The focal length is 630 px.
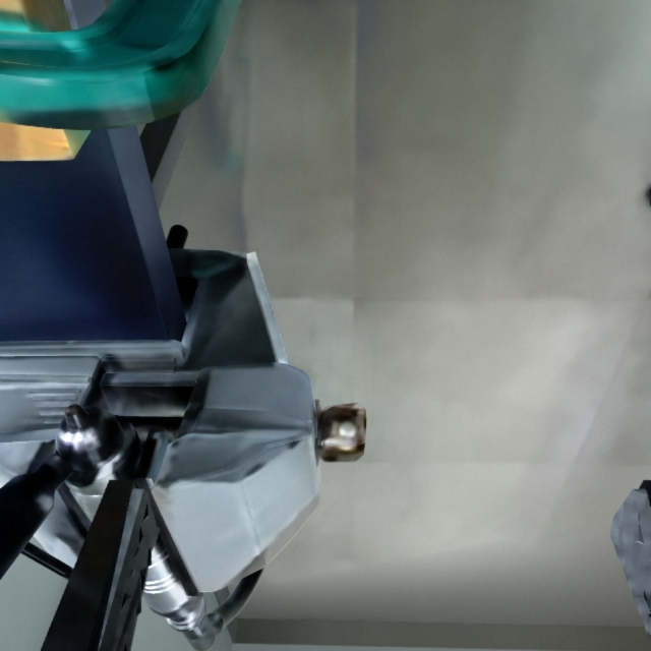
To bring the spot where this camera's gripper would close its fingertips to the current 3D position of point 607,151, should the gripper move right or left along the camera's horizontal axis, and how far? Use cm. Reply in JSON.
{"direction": "right", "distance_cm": 46.9}

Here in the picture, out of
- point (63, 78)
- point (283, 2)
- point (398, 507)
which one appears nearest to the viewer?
point (63, 78)

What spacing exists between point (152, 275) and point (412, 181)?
0.951 m

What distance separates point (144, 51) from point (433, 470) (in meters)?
1.739

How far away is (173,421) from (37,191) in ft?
0.314

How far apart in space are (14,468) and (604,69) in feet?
3.427

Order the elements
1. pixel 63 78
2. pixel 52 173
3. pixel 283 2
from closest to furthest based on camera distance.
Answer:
1. pixel 63 78
2. pixel 52 173
3. pixel 283 2

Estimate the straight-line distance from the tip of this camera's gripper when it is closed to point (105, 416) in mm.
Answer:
100

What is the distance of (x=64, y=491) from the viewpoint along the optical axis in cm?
18.9

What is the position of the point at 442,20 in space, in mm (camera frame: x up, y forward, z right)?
(451, 934, 174)

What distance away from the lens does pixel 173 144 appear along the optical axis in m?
0.476

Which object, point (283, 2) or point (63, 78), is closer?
point (63, 78)

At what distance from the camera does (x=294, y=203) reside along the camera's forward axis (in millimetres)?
1167

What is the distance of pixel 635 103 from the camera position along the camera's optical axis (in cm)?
101.3

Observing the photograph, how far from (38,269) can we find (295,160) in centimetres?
91.6

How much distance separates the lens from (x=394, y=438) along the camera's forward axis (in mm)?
1678

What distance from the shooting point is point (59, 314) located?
0.246m

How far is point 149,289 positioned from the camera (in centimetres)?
23.5

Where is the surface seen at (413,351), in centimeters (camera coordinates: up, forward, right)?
(-5.9, 143.7, 20.0)

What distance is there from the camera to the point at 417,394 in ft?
5.066

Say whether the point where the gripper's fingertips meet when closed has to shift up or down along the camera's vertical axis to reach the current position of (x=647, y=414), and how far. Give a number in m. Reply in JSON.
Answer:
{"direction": "down", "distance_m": 0.188}

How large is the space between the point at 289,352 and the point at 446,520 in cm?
88.6

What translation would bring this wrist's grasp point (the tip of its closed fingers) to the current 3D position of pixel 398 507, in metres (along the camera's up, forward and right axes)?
(-0.521, 1.811, 0.211)

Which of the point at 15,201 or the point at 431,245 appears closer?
the point at 15,201

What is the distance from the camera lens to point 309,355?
4.782ft

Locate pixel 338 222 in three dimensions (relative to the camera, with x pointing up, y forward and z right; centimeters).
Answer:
(19.5, 119.3, 2.4)

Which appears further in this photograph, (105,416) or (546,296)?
(546,296)
